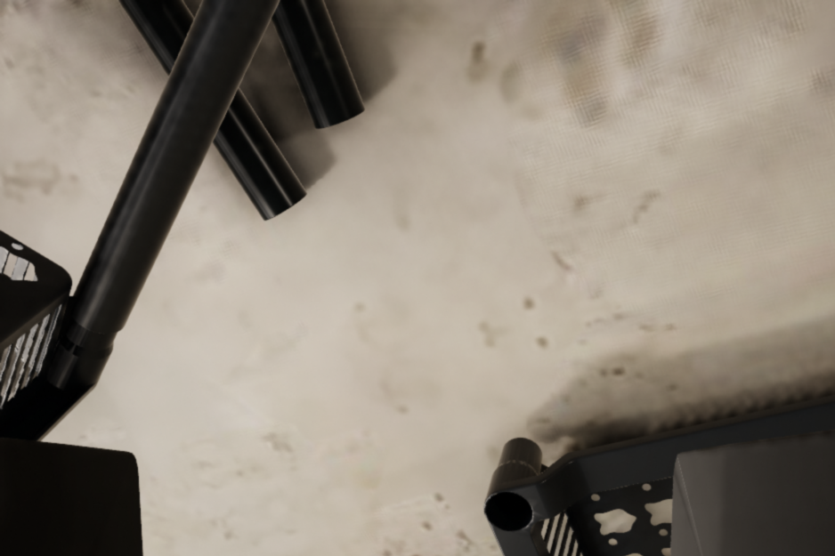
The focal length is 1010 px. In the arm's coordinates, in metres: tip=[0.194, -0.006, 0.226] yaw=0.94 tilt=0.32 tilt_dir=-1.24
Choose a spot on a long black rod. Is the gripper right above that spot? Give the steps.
Long black rod: at (246, 146)
Where the gripper would land: (591, 30)
Error right in the picture ≈ -0.108 m
Error up in the picture ≈ -0.038 m
Picture right, in the arm's axes = (cos(yaw), sin(yaw)) = (cos(0.94), sin(0.94)) = (0.590, 0.808)
Picture up, in the arm's axes = (-sin(yaw), cos(yaw)) = (-0.808, 0.590)
Move = error right × picture right + error up × picture up = -0.108 × (0.590, 0.808) + (-0.038) × (-0.808, 0.590) = (-0.033, -0.110) m
Target = tip + move = (0.194, -0.006) + (-0.033, -0.110) = (0.161, -0.116) m
Distance to move = √((-0.033)² + (-0.110)²) = 0.115 m
Lined up (within 0.02 m)? 0.115 ≥ 0.02, so no
